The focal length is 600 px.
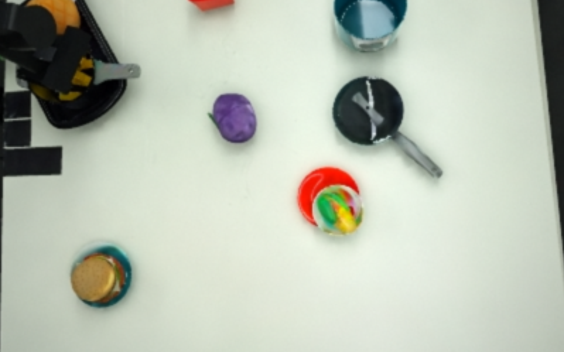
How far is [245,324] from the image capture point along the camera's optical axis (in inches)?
38.17

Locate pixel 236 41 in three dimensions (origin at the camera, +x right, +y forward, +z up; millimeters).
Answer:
(-78, 1022, 232)

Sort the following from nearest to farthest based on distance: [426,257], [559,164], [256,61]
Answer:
[426,257], [256,61], [559,164]

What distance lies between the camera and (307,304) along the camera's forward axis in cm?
96.3

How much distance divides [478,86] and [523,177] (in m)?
0.16

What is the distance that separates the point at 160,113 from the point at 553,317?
713 millimetres

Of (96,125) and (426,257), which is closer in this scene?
(426,257)

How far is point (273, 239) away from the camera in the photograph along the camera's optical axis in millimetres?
979

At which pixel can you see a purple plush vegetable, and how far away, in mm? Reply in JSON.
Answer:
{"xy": [239, 122], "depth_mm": 944}

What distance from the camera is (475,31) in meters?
0.98

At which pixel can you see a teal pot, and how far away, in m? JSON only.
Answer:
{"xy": [371, 3], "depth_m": 1.003}

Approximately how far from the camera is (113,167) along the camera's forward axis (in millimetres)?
1020

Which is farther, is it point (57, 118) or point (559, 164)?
point (559, 164)

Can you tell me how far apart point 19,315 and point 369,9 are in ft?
2.58

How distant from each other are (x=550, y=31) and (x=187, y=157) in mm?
929

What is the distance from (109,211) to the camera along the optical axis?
1.01 m

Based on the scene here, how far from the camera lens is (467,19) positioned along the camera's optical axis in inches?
38.80

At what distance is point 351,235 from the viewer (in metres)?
0.97

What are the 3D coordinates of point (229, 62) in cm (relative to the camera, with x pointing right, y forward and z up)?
(-9.0, 101.9, 19.5)
